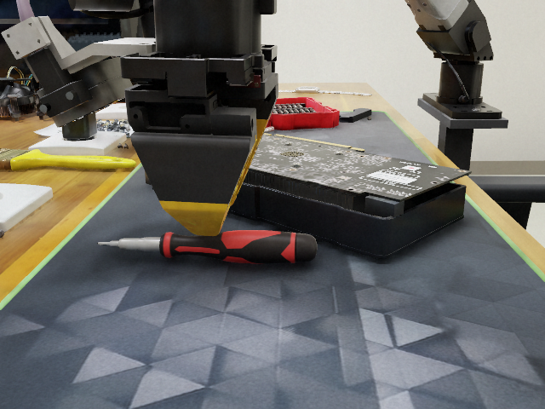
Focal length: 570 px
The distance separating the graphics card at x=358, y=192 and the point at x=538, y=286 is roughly 11 cm.
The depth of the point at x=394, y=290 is 31 cm.
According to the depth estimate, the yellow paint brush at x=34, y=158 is 57 cm from the camera.
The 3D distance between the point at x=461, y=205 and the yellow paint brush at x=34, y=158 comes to 41 cm.
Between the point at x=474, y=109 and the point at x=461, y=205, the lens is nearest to the point at x=461, y=205.
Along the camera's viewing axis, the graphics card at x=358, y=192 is 35 cm out.
